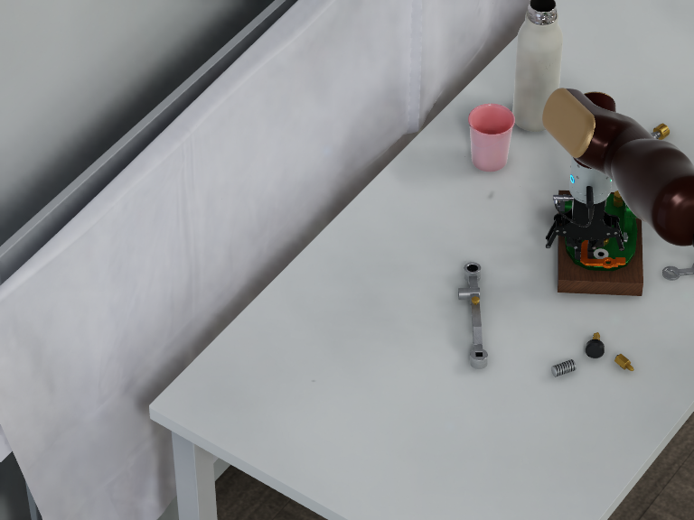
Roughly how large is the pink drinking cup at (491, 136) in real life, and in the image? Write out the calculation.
True span ≈ 9.9 cm
Opposite edges: (491, 104), (491, 171)
Span in the image = 171 - 104 = 67 px
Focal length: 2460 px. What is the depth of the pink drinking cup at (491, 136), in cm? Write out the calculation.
Depth = focal length * true span / span in the image = 2460 * 9.9 / 67 = 363.5 cm
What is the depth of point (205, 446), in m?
3.274
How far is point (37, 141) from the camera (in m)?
3.373
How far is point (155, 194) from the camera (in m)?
3.224
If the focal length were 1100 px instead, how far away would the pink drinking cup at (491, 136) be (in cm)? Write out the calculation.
Depth = focal length * true span / span in the image = 1100 * 9.9 / 67 = 162.5 cm
